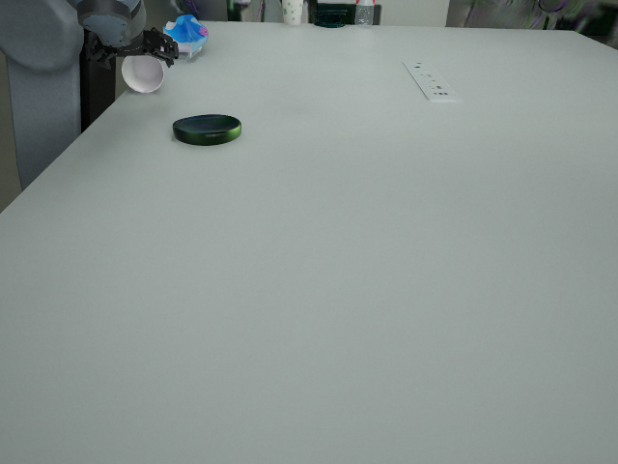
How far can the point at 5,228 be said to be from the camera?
1.653ft

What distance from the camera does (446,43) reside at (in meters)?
1.333

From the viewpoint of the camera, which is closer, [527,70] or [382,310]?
[382,310]

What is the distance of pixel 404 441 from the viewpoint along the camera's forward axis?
31.0cm

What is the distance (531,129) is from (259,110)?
456 millimetres

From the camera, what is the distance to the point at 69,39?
0.770 meters

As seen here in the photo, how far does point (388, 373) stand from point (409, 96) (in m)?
0.686

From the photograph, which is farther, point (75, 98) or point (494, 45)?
point (494, 45)

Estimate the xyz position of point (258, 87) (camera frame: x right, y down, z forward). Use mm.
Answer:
(-100, -284, 942)

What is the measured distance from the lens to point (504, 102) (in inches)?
35.48

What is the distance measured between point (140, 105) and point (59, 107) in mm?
157

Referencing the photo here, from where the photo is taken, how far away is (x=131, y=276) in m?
0.443

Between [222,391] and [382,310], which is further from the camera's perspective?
[382,310]

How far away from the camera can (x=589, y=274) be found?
1.525ft

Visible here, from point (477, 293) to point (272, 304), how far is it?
0.610 feet

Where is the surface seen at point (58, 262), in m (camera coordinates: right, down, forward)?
(-0.239, 0.029, 0.458)

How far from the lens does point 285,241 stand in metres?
0.498
